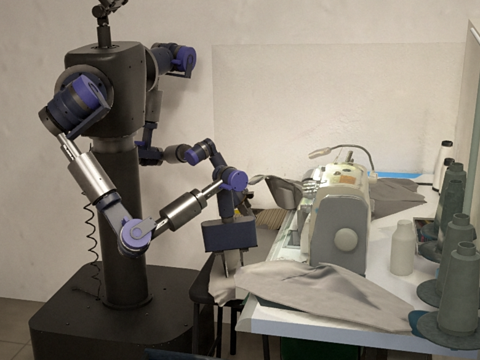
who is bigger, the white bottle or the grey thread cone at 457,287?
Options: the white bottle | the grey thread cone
the grey thread cone

